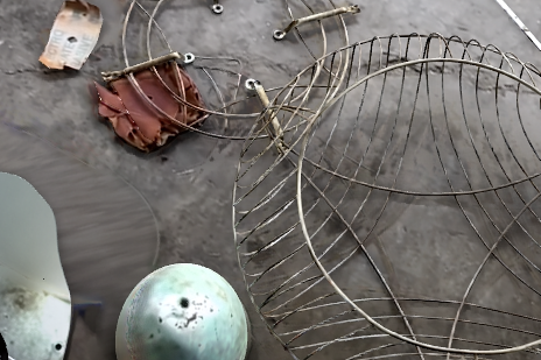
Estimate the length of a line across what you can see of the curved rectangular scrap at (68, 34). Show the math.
True span ≈ 5.1 cm
Edge pixels: (51, 28), (95, 45)
Span in the image = sqrt((95 - 51)^2 + (45 - 28)^2) = 47 px
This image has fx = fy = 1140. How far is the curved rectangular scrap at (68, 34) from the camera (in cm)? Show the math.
Distance = focal length * true span / span in the image = 1140 * 5.1 / 47 = 123.7 cm
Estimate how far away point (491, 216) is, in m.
1.113
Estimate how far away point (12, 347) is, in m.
0.997
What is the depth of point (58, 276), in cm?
103.6
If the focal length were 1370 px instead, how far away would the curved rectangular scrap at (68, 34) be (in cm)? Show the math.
Distance = focal length * true span / span in the image = 1370 * 5.1 / 47 = 148.7 cm
